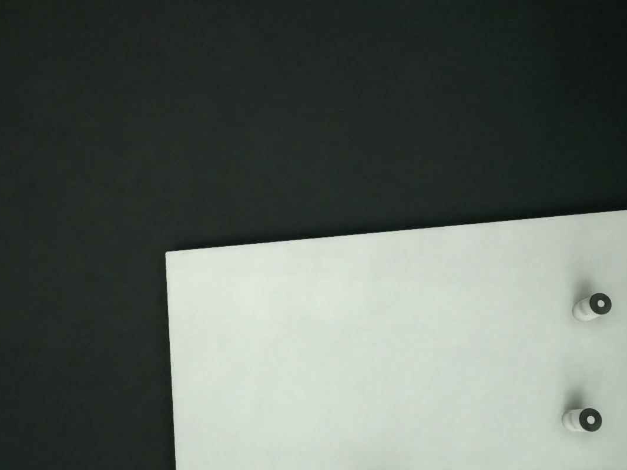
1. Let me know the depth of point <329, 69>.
roughly 31.6 cm
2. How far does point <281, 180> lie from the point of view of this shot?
roughly 30.4 cm
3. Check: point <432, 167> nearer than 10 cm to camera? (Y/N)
N
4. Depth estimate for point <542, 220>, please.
roughly 29.4 cm
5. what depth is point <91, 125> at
roughly 30.9 cm
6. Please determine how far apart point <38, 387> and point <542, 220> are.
roughly 20.1 cm
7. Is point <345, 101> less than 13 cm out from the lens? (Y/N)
N
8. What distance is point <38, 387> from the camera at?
roughly 28.3 cm
